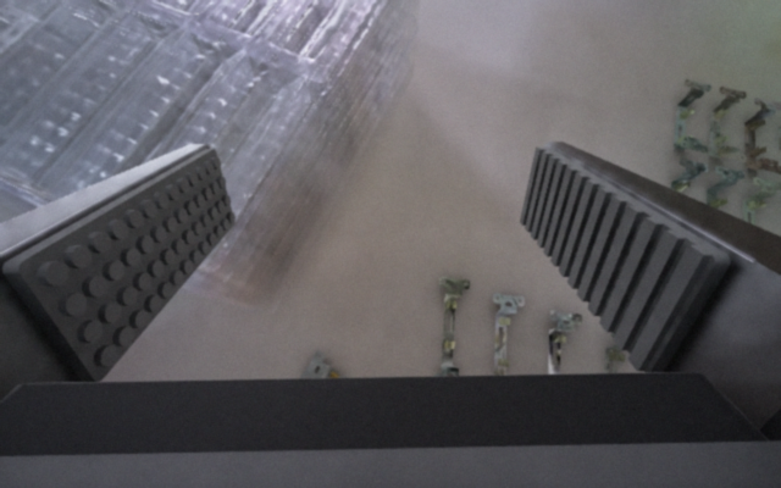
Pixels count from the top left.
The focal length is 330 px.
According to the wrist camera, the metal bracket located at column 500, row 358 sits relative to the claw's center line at 236 mm down.
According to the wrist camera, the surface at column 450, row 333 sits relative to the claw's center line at 220 mm down.
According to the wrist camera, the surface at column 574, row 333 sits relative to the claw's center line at 222 mm down.
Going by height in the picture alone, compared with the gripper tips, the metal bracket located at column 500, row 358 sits lower.
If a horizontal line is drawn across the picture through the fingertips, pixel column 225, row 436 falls below it.
